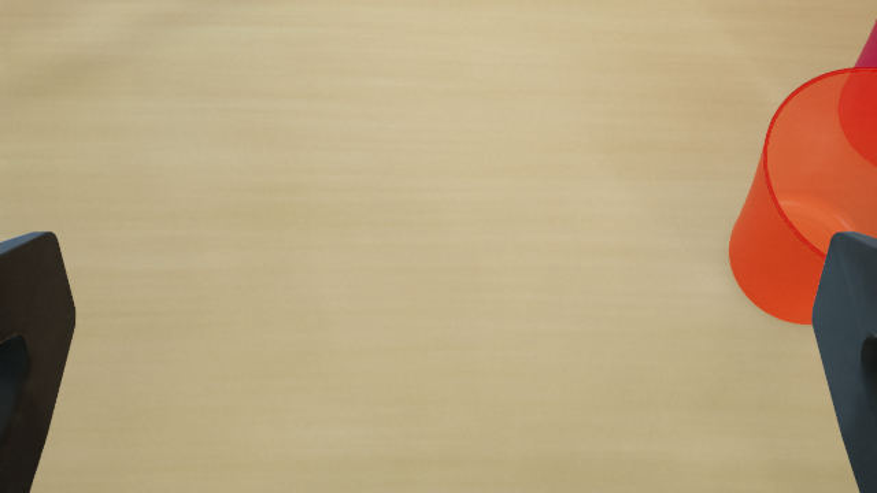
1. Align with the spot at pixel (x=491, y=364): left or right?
Right
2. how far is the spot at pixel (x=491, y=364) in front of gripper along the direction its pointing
Around 7.2 inches
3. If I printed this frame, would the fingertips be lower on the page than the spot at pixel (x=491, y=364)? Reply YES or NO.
NO
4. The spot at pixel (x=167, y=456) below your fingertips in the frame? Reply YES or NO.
YES
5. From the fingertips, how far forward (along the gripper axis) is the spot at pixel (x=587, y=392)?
Around 6.8 inches
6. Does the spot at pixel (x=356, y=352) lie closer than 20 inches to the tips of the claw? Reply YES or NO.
YES
